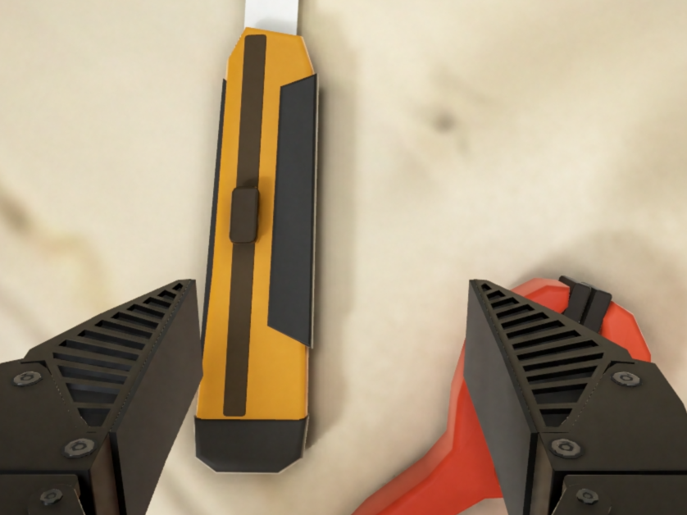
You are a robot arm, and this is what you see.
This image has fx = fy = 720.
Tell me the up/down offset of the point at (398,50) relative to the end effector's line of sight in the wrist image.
up: 62 mm
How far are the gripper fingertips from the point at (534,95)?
104 mm
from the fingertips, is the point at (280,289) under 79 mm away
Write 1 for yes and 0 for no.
1
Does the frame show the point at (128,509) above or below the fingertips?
below
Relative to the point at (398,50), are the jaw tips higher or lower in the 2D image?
lower
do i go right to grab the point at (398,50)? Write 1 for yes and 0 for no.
1
